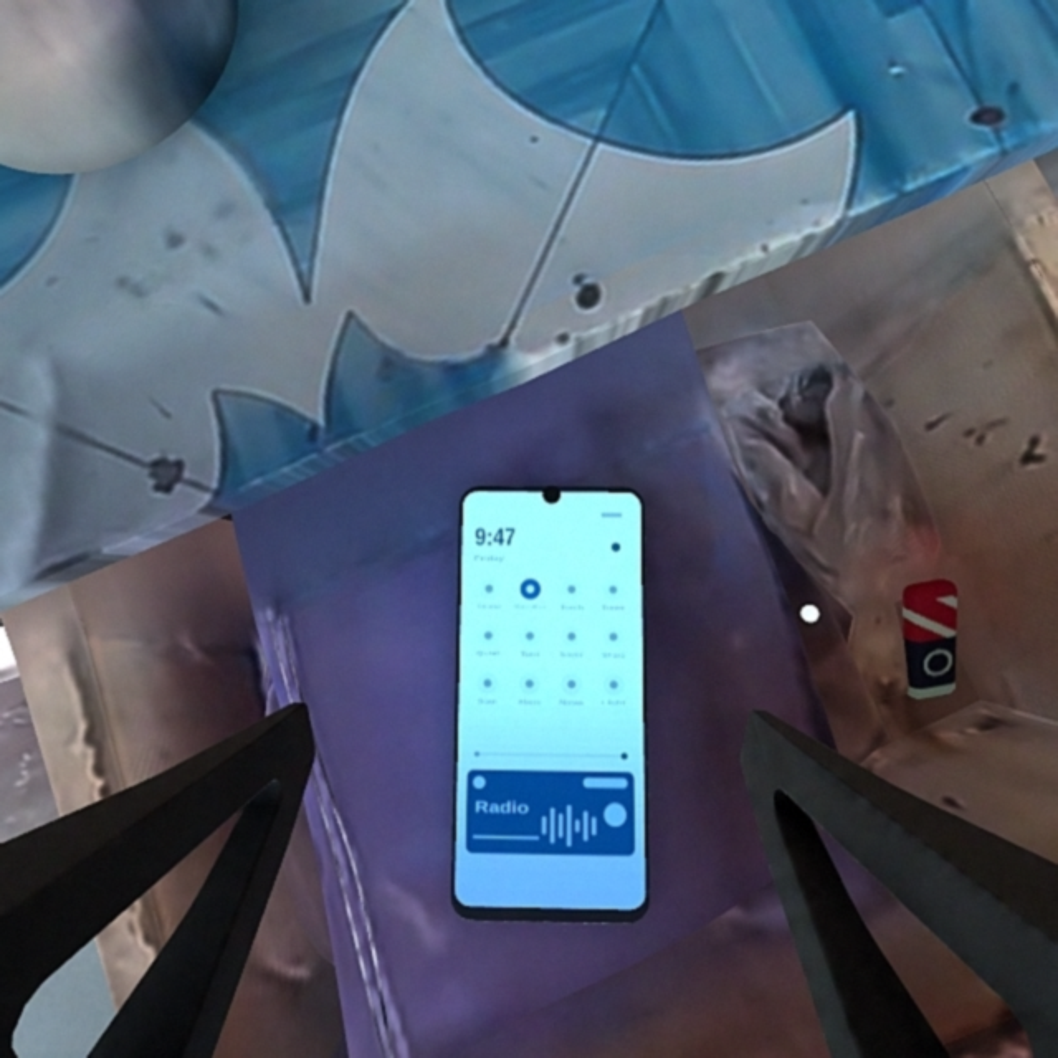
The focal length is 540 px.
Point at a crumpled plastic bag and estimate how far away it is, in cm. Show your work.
Position in the image: (862, 543)
Edge pixels: (775, 533), (912, 467)
Span in pixels = √((912 − 775)² + (533 − 467)²) = 152 px
True span ≈ 6.6 cm
Depth = focal length × true span / span in pixels = 540 × 6.6 / 152 = 23.4 cm
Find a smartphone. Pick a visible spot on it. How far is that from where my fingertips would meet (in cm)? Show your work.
Where the fingertips would meet: at (527, 730), depth ≈ 11.1 cm
Smartphone: at (521, 832), depth ≈ 19.4 cm
Ahead = object depth − fingertip depth = 19.4 − 11.1 = 8.3 cm
Right of the fingertips ≈ -0.2 cm
Down from the fingertips ≈ 6.8 cm
Total distance = √(ahead² + right² + down²) = √(8.3² + (-0.2)² + 6.8²) = 10.7 cm
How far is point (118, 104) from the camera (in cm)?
12.3
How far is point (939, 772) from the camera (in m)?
0.234
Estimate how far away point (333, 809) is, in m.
0.201
